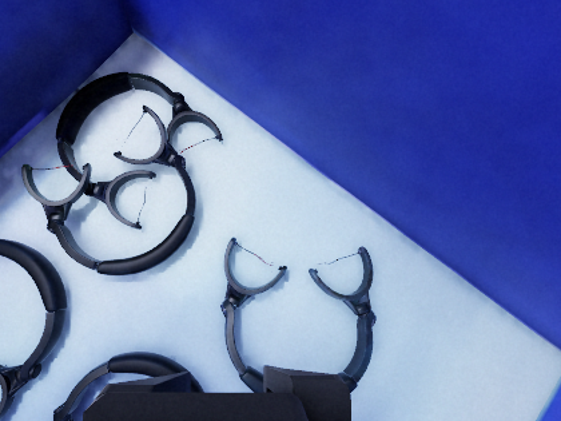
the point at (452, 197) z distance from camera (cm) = 28.6
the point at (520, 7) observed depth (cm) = 15.9
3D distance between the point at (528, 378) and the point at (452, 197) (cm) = 24.9
